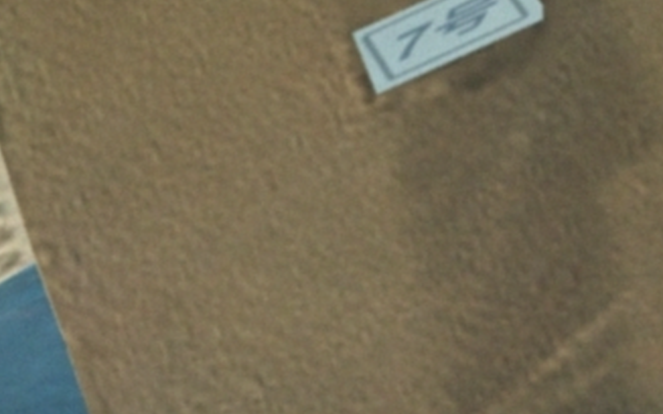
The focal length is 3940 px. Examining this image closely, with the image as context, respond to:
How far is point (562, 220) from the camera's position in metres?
0.86

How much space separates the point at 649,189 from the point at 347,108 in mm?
72

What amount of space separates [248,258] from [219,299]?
13mm

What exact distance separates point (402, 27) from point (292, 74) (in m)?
0.03

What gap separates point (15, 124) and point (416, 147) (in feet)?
0.32

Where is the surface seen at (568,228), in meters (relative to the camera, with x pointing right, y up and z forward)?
(0.052, -0.005, 0.863)

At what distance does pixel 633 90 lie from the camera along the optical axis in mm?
843

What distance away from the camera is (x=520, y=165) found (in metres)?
0.86

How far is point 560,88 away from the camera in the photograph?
85.1 centimetres

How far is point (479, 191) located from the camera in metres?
0.87

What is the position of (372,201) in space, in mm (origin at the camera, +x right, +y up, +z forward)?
(9, 1, 880)

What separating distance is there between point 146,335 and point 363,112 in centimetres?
8.1

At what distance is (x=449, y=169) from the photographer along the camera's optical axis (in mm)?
870

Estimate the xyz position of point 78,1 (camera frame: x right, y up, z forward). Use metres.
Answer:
(-0.057, 0.046, 0.888)

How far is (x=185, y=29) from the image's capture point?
880 mm

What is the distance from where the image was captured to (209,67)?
0.88 metres

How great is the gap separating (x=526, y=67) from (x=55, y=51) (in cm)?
11.2

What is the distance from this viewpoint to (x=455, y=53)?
2.816 ft
